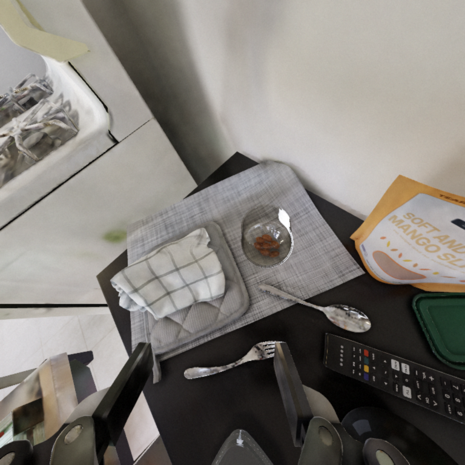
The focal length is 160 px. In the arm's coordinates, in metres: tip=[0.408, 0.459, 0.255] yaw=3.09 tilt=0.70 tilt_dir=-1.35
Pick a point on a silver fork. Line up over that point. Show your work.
Silver fork: at (260, 350)
Where the gripper would land: (247, 317)
Error right in the picture ≈ 0.018 m
Error up in the picture ≈ -0.047 m
Picture right, in the arm's axes = (cos(yaw), sin(yaw)) = (cos(3.09), sin(3.09)) = (-0.999, 0.052)
Picture up, in the arm's axes = (-sin(yaw), cos(yaw)) = (-0.052, -0.999)
Move = error right × picture right + error up × picture up = 0.018 × (-0.999, 0.052) + (-0.047) × (-0.052, -0.999) = (-0.016, 0.048) m
New position = tip + move = (0.408, 0.459) + (-0.016, 0.048) = (0.392, 0.507) m
Length of the move = √((-0.016)² + 0.048²) = 0.051 m
Lined up already (within 0.02 m)? 0.051 ≥ 0.02, so no
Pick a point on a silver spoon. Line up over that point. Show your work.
Silver spoon: at (359, 323)
Where the gripper would land: (247, 317)
Error right in the picture ≈ 0.169 m
Error up in the picture ≈ -0.005 m
Picture right, in the arm's axes = (cos(yaw), sin(yaw)) = (cos(3.09), sin(3.09)) = (-0.999, 0.052)
Picture up, in the arm's axes = (-sin(yaw), cos(yaw)) = (-0.052, -0.999)
Move = error right × picture right + error up × picture up = 0.169 × (-0.999, 0.052) + (-0.005) × (-0.052, -0.999) = (-0.169, 0.014) m
New position = tip + move = (0.408, 0.459) + (-0.169, 0.014) = (0.239, 0.473) m
Length of the move = √((-0.169)² + 0.014²) = 0.170 m
Lined up already (within 0.02 m)? 0.170 ≥ 0.02, so no
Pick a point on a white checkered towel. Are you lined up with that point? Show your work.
White checkered towel: at (173, 278)
Where the gripper would land: (247, 317)
Error right in the picture ≈ -0.113 m
Error up in the picture ≈ 0.062 m
Picture right, in the arm's axes = (cos(yaw), sin(yaw)) = (cos(3.09), sin(3.09)) = (-0.999, 0.052)
Picture up, in the arm's axes = (-sin(yaw), cos(yaw)) = (-0.052, -0.999)
Move = error right × picture right + error up × picture up = -0.113 × (-0.999, 0.052) + 0.062 × (-0.052, -0.999) = (0.110, -0.068) m
New position = tip + move = (0.408, 0.459) + (0.110, -0.068) = (0.518, 0.391) m
Length of the move = √(0.110² + (-0.068)²) = 0.129 m
Lined up (within 0.02 m)? 0.129 ≥ 0.02, so no
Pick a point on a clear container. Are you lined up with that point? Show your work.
Clear container: at (261, 219)
Where the gripper would land: (247, 317)
Error right in the picture ≈ 0.041 m
Error up in the picture ≈ 0.167 m
Picture right, in the arm's axes = (cos(yaw), sin(yaw)) = (cos(3.09), sin(3.09)) = (-0.999, 0.052)
Picture up, in the arm's axes = (-sin(yaw), cos(yaw)) = (-0.052, -0.999)
Move = error right × picture right + error up × picture up = 0.041 × (-0.999, 0.052) + 0.167 × (-0.052, -0.999) = (-0.050, -0.165) m
New position = tip + move = (0.408, 0.459) + (-0.050, -0.165) = (0.358, 0.294) m
Length of the move = √((-0.050)² + (-0.165)²) = 0.172 m
Lined up (within 0.02 m)? 0.172 ≥ 0.02, so no
